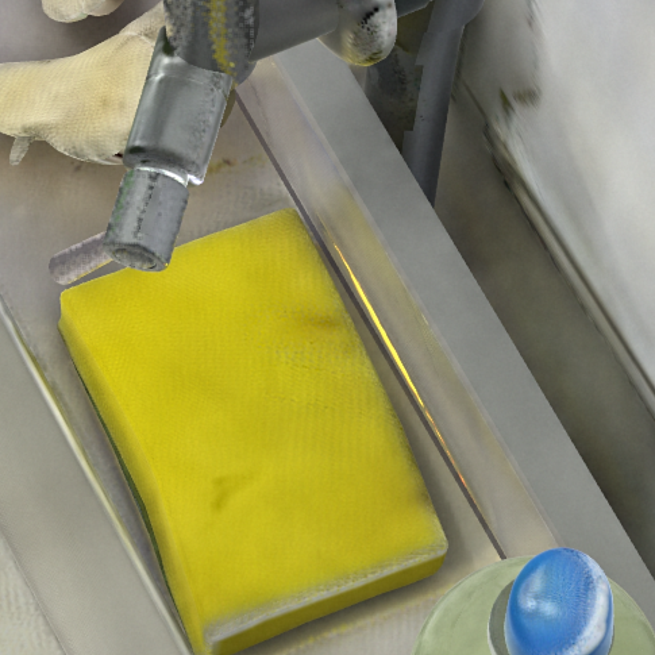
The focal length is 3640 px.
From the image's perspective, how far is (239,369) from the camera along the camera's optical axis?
41.81 inches

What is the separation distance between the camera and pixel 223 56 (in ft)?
3.057

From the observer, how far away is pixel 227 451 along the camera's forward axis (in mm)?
1051

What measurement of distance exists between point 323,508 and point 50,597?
0.252 metres

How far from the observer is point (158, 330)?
3.496 feet

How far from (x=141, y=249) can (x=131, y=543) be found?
0.166 m

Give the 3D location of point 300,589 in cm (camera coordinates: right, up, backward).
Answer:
(-0.8, -7.5, -103.7)

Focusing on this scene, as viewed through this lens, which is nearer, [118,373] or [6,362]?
[118,373]

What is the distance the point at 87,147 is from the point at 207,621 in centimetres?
14.6

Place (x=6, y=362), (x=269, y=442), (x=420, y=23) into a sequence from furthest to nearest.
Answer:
(x=6, y=362) > (x=269, y=442) > (x=420, y=23)

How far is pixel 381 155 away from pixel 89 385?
11.9cm

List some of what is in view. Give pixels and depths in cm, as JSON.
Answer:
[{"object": "yellow sponge", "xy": [228, 453], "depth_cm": 105.0}, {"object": "tap lever", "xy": [162, 197], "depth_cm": 93.0}]

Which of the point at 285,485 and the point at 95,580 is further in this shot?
the point at 95,580

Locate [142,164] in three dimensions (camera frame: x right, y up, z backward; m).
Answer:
(-0.048, 0.042, -0.936)

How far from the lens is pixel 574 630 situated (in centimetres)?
83.7

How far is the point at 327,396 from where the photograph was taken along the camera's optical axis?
105.9 cm

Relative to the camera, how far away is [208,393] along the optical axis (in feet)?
3.474

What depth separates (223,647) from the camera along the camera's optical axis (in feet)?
3.424
